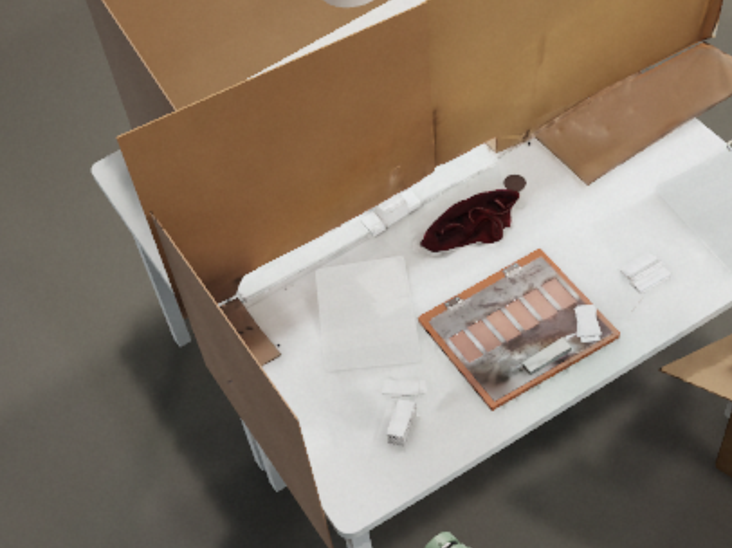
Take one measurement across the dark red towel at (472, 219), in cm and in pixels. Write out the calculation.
Real span ≈ 18.9 cm
Opposite edges: (429, 227), (511, 213)
Span in the image = √((511 − 429)² + (227 − 213)²) = 83 px
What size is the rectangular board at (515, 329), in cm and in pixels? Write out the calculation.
Real span ≈ 30.7 cm
Opposite edges: (454, 364), (580, 292)
Span in the image = √((580 − 454)² + (364 − 292)²) = 145 px
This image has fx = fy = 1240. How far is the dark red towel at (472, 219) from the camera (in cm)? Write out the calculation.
Depth = focal length × real span / span in the image = 1240 × 18.9 / 83 = 282.4 cm
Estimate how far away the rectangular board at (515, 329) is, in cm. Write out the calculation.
Depth = focal length × real span / span in the image = 1240 × 30.7 / 145 = 262.5 cm
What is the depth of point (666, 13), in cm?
270.5
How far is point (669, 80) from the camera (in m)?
2.809
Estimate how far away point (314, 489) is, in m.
2.378
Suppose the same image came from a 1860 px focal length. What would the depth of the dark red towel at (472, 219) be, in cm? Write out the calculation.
Depth = focal length × real span / span in the image = 1860 × 18.9 / 83 = 423.5 cm
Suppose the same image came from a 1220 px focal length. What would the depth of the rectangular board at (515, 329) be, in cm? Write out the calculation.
Depth = focal length × real span / span in the image = 1220 × 30.7 / 145 = 258.3 cm
